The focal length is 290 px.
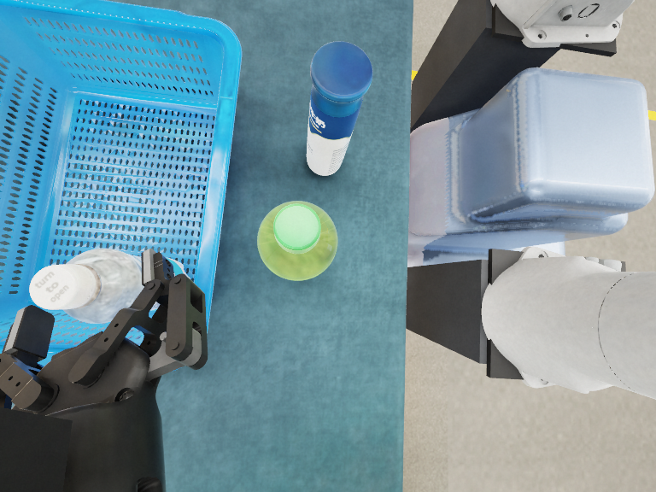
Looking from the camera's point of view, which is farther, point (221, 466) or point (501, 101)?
point (501, 101)

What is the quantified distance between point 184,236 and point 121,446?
0.27 m

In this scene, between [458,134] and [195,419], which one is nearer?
[195,419]

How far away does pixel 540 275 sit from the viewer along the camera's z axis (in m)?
0.34

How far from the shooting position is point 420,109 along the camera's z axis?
0.69m

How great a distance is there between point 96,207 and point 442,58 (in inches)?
26.24

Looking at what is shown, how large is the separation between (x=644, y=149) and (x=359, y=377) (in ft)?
1.68

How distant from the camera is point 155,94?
1.217 ft

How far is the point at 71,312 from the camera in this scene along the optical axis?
0.21 m

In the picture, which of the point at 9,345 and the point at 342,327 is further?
the point at 342,327

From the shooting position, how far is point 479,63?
514 mm

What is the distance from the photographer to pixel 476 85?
1.869ft

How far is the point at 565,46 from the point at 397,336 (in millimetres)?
517

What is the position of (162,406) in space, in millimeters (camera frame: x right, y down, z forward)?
(-195, 189, 339)

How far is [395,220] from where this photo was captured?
39.2 centimetres

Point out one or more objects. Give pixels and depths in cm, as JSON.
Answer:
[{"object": "blue basket", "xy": [209, 38], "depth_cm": 29.8}]

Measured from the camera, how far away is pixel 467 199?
52.8 centimetres

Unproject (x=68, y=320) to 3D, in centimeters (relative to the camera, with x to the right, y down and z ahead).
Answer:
(-28.1, 8.1, 31.1)
